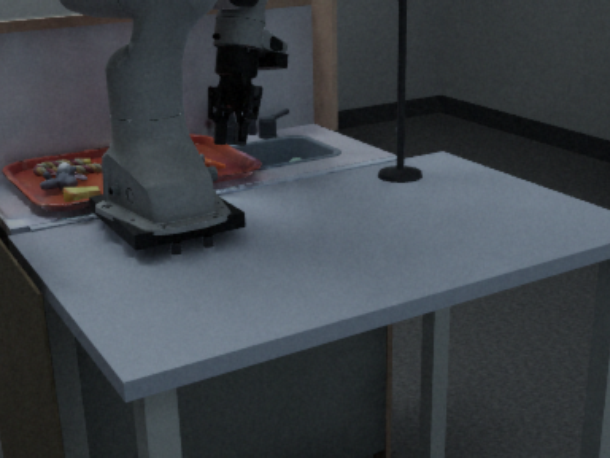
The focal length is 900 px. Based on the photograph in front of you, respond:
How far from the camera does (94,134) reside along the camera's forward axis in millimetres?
1725

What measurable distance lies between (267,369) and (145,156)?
59.2 cm

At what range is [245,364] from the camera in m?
1.020

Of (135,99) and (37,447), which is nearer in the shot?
(135,99)

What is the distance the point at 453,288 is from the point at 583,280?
76.68 inches

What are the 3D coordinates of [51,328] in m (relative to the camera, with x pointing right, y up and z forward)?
(-0.388, -0.152, 1.377)

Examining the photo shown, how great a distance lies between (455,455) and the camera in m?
2.060

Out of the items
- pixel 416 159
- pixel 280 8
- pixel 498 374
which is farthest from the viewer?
pixel 498 374

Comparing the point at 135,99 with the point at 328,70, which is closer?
the point at 135,99

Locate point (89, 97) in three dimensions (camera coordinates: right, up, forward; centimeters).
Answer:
(-40.6, 24.7, 169.9)

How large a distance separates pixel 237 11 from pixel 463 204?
50.4 cm

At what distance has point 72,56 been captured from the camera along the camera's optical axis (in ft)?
5.445

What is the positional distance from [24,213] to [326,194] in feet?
1.618

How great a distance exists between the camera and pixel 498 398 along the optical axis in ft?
7.503

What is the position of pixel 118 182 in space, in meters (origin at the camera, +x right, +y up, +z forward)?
(-0.276, 0.069, 1.329)

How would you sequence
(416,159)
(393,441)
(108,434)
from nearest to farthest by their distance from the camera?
(108,434)
(416,159)
(393,441)

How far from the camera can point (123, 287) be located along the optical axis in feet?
3.864

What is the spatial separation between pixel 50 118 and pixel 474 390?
50.46 inches

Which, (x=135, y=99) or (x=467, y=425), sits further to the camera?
(x=467, y=425)

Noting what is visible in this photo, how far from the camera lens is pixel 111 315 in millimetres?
1098

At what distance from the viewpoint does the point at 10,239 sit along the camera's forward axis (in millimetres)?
1354

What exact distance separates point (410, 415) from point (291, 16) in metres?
1.009

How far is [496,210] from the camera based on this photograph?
1424 mm
